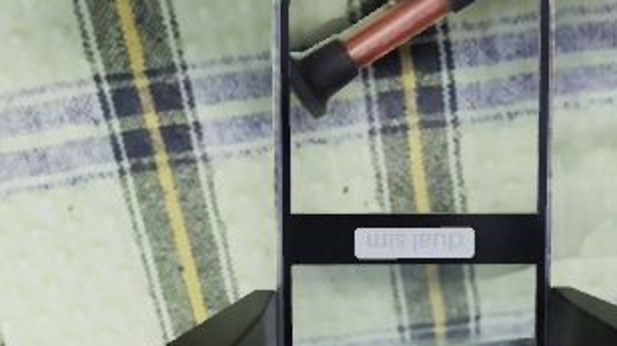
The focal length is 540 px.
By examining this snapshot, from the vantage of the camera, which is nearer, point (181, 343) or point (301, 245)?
point (181, 343)

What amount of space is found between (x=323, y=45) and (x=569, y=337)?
0.086 metres

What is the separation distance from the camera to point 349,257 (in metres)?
0.100

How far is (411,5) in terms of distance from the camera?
0.426 ft

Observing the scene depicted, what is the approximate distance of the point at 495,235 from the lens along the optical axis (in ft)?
0.319

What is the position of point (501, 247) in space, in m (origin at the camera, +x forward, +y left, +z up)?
(0.097, -0.036, -0.014)

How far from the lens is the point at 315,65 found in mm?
134

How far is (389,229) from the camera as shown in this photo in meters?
0.099

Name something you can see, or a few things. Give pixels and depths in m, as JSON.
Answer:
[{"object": "screwdriver", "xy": [389, 21], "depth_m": 0.131}]

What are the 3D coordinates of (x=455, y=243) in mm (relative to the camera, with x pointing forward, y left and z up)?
(98, -27, -13)

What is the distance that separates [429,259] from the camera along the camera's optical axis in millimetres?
99

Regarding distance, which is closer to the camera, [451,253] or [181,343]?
[181,343]

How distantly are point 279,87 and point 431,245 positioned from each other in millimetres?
40

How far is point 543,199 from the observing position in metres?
0.096

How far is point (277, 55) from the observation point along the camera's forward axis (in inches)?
3.89
